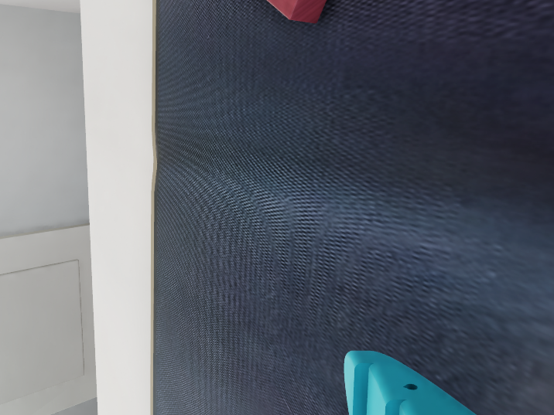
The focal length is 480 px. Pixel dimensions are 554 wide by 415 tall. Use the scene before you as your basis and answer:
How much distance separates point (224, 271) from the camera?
0.20m

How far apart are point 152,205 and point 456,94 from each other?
0.17 m

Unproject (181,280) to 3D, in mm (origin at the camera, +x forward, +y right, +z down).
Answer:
(229, -46, 35)

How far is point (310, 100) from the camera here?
0.15 m

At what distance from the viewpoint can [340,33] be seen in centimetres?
13.5

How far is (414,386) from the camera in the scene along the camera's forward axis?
2.38 inches

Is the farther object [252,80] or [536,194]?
[252,80]

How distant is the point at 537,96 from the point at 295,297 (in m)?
0.10

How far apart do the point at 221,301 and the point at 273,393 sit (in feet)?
0.14

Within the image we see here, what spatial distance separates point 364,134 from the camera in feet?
0.43

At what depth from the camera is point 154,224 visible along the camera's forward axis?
0.24 metres

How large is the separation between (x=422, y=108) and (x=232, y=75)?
8.1 cm

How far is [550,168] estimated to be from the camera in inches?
3.84

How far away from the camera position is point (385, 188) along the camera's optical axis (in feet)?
0.43

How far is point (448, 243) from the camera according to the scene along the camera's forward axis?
11.8 centimetres

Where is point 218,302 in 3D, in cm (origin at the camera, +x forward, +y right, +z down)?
(20.5, -2.5, 4.1)

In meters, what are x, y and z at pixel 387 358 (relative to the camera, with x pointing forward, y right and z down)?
(0.069, 0.016, 0.022)

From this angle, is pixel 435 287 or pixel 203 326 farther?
pixel 203 326

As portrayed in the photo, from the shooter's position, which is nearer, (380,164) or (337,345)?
(380,164)

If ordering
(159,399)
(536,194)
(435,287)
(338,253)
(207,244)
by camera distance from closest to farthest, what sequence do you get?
(536,194)
(435,287)
(338,253)
(207,244)
(159,399)

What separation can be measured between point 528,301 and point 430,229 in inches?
1.07

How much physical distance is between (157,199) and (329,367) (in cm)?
12.4

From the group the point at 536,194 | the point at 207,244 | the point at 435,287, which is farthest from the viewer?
the point at 207,244
